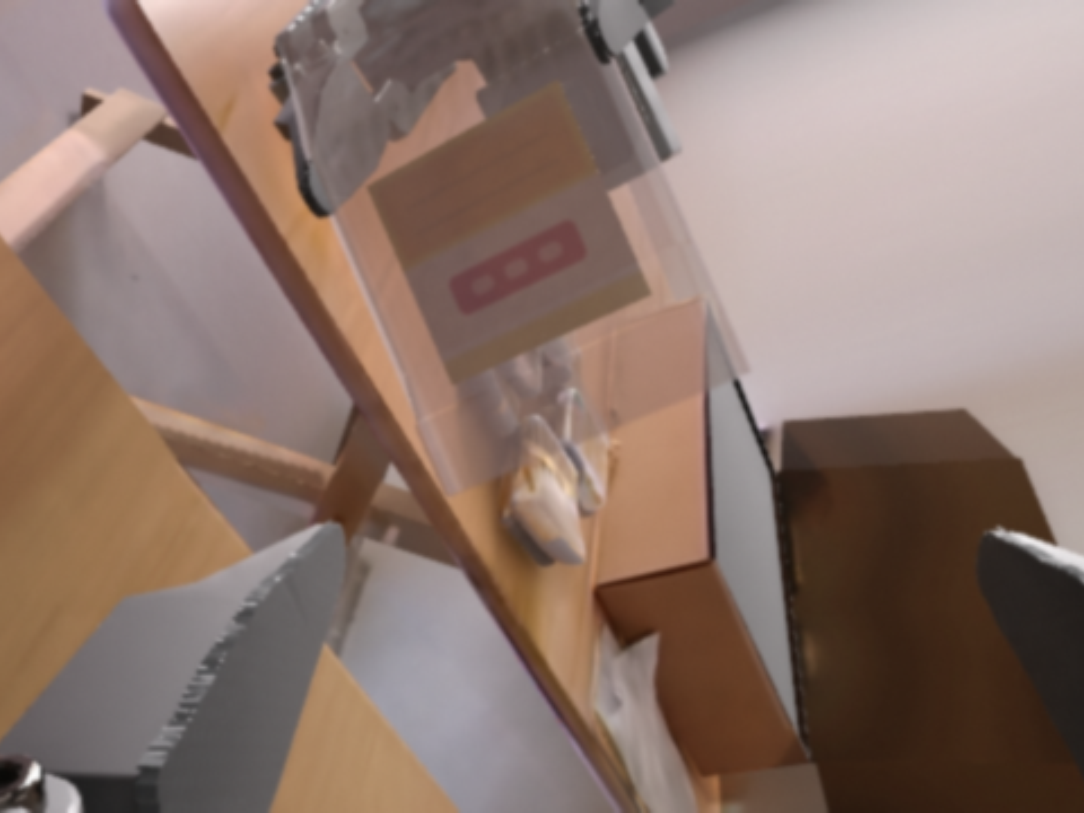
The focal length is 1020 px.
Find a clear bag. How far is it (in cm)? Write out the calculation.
Location: (534, 159)
Opposite edges: (350, 265), (651, 142)
Size in the image = √((651 − 350)² + (265 − 142)²) = 325 px
Physical size ≈ 6.1 cm
Depth = focal length × physical size / size in the image = 1020 × 6.1 / 325 = 19.1 cm
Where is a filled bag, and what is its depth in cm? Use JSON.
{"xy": [545, 516], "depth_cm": 58.4}
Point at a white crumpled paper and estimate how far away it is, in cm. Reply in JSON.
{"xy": [622, 714], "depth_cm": 65.8}
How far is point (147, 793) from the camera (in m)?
0.071
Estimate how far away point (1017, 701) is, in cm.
80.0
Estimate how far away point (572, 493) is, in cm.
63.0
